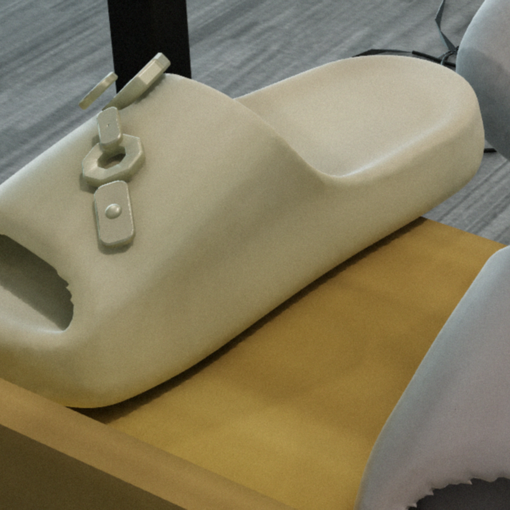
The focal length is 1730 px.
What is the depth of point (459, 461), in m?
0.491
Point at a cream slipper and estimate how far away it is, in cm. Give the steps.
Location: (68, 239)
Edge pixels: (130, 79), (278, 305)
Size in pixels = √((278 − 130)² + (305 − 79)²) = 270 px
Real size ≈ 9.5 cm
Depth = focal length × real size ÷ size in pixels = 1730 × 9.5 ÷ 270 = 60.9 cm
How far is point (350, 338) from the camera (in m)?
0.609
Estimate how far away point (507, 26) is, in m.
1.125
